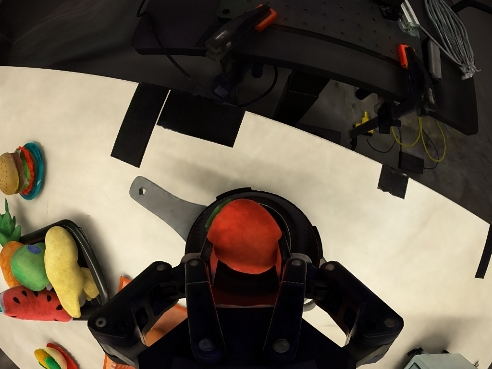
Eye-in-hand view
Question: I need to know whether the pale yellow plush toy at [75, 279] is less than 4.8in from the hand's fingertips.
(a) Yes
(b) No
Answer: b

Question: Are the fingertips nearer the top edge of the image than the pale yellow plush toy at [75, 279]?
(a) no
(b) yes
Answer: b

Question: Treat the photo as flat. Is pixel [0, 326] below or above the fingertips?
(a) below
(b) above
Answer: a

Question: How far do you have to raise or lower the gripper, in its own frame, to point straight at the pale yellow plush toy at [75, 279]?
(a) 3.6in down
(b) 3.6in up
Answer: a

